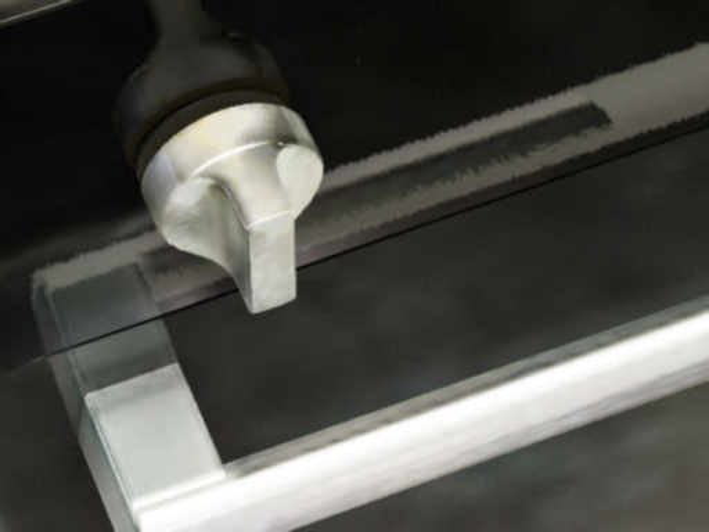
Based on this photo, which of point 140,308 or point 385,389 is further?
point 385,389

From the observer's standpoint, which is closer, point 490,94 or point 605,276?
point 490,94

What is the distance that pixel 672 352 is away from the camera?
0.59m

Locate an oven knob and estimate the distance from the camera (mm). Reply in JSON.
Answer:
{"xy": [218, 151], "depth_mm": 488}

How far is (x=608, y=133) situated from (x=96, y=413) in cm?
14.1

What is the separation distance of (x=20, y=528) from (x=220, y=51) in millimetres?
191

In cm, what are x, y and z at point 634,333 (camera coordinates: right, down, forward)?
(7.0, 1.7, 59.0)

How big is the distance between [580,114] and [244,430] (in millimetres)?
134

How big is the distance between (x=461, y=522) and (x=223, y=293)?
0.20 metres

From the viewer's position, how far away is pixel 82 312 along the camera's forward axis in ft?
1.79

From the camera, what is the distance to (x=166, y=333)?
0.57 meters

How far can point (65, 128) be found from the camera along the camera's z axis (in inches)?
19.06

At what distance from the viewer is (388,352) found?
62.3 centimetres

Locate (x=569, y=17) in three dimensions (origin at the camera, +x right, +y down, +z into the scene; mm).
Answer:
(47, -55, 523)

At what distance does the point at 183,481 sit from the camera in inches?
22.37

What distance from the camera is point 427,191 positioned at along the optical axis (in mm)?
561

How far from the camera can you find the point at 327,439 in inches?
22.62

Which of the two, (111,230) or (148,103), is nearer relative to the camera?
(148,103)
